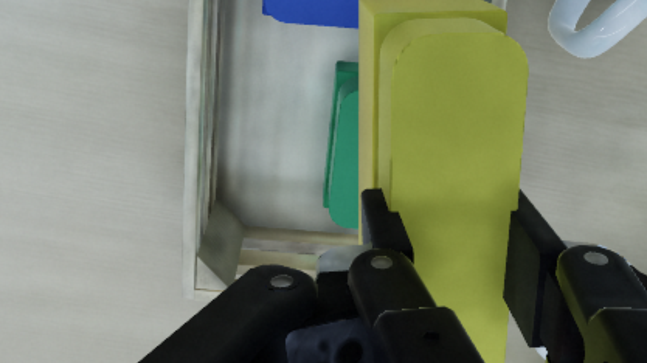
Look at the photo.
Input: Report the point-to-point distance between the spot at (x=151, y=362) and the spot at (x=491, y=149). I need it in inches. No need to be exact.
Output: Around 3 inches.
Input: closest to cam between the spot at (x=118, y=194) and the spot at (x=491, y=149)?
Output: The spot at (x=491, y=149).
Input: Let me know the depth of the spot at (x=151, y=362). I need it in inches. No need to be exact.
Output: Around 4 inches.
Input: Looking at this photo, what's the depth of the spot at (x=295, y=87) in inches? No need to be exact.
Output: Around 12 inches.
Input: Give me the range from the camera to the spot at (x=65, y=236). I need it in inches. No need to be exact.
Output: Around 13 inches.
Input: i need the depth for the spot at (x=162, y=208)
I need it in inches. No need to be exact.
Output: Around 13 inches.
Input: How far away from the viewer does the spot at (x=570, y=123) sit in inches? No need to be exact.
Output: Around 13 inches.
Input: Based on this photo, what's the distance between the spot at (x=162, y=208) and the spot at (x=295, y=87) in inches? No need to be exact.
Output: Around 4 inches.
